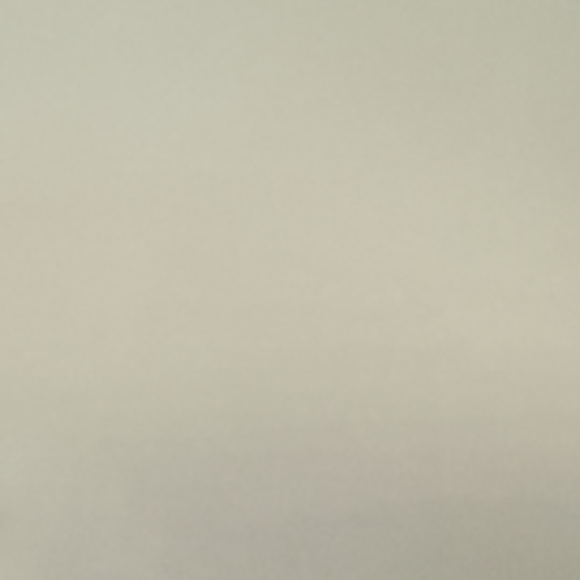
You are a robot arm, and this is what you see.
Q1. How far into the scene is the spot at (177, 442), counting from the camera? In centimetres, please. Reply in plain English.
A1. Depth: 15.8cm.

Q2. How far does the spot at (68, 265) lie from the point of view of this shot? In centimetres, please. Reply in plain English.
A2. Depth: 16.6cm.

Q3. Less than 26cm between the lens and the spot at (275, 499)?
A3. yes

